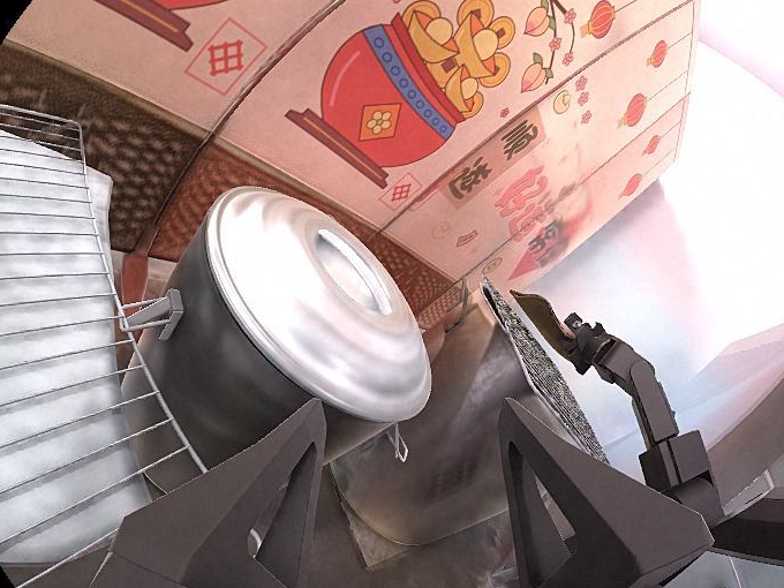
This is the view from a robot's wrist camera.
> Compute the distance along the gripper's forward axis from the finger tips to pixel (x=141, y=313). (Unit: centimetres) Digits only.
11.7
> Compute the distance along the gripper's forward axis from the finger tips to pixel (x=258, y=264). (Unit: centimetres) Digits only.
15.1
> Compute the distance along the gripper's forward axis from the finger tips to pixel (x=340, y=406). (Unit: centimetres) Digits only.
10.1
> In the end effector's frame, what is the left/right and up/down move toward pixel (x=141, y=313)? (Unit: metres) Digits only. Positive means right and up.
[-0.234, -0.026]
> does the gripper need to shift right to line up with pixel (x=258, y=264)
no
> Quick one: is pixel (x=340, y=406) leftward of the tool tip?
yes
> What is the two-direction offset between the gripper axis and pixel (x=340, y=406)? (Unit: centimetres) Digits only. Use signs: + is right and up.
[-5.4, -9.7]
